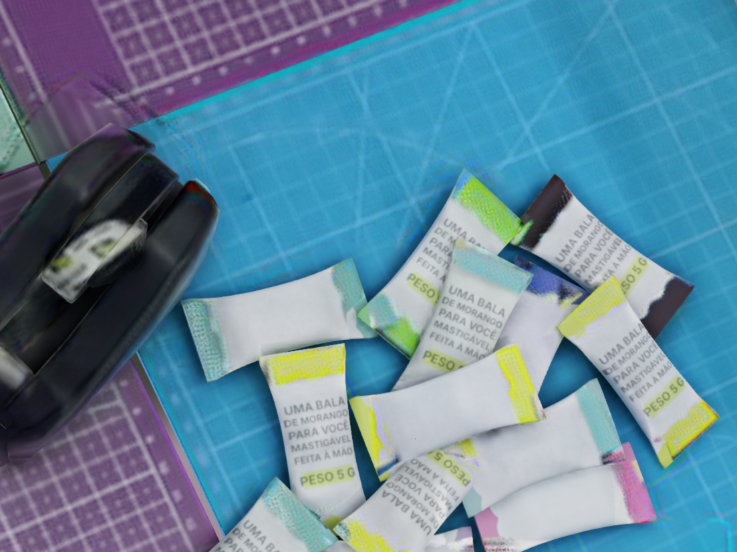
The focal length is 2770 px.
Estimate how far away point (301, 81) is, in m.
0.923
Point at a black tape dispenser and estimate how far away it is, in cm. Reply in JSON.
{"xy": [57, 307], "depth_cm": 86.5}
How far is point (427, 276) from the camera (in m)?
0.902
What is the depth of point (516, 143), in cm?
93.9
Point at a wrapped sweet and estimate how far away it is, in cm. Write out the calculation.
Pixel: (426, 424)
Edges: (364, 440), (529, 377)
Size in pixels = √((529 - 364)² + (440 - 377)²) = 177 px
True size ≈ 5.8 cm
Distance from the camera = focal length × true size / size in pixels = 2770 × 5.8 / 177 = 90.8 cm
